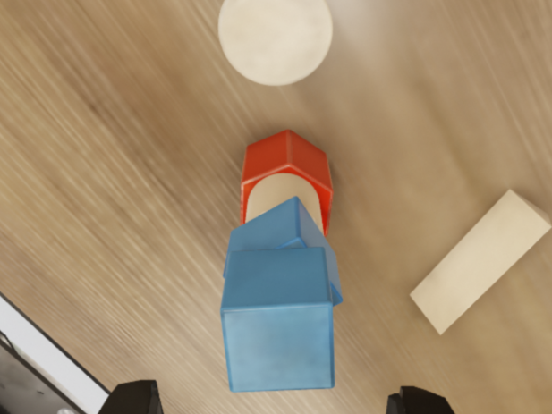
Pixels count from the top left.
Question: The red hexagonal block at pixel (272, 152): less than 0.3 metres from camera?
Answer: Yep.

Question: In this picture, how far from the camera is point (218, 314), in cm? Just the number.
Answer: 30.4

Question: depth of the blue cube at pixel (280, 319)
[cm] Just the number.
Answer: 14.5

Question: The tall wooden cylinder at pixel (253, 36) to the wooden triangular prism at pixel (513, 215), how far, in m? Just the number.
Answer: 0.173

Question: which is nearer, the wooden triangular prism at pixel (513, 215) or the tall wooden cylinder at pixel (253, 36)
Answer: tall wooden cylinder

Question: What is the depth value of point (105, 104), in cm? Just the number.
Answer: 24.9

